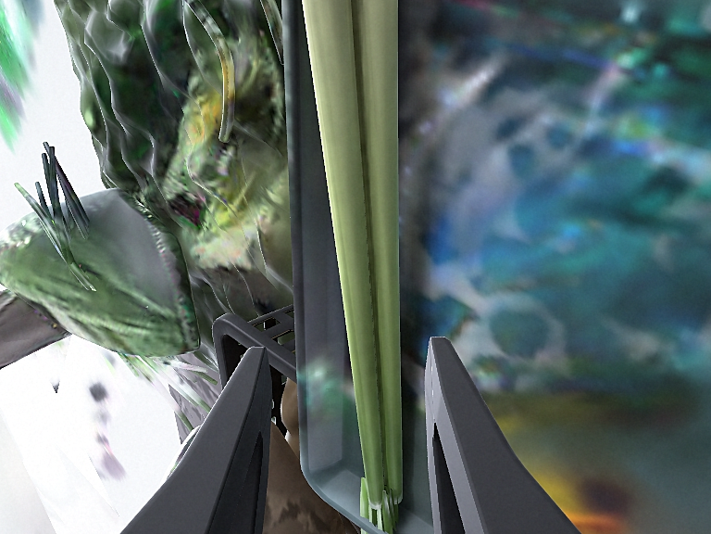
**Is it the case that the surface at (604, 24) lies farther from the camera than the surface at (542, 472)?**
no

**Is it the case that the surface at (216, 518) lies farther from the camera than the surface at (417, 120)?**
no

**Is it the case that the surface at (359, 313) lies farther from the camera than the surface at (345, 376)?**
no

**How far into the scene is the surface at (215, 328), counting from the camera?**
55.7 cm

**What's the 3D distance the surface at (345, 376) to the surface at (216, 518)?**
20.3 cm

